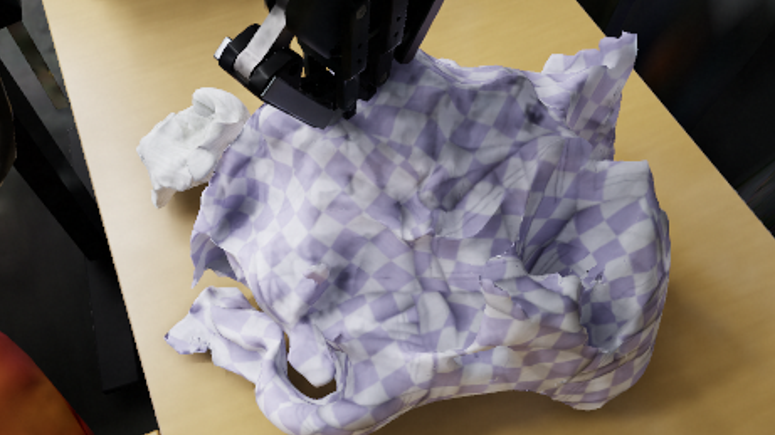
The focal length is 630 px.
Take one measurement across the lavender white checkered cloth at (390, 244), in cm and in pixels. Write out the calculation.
Actual span ≈ 27.3 cm
Opposite edges: (193, 271), (661, 208)
Span in the image = √((661 − 193)² + (271 − 208)²) = 472 px
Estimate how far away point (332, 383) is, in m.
0.421
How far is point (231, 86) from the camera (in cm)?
54.1
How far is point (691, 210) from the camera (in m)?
0.482
